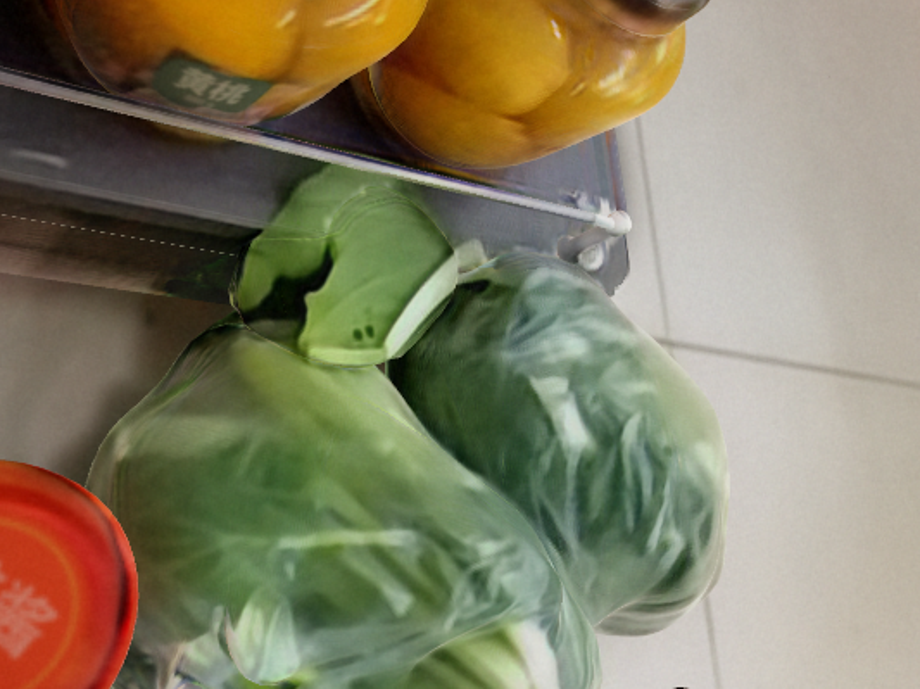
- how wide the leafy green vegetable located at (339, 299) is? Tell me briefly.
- I'd estimate 94 millimetres.
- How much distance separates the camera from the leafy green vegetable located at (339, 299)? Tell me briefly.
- I'd say 398 millimetres.
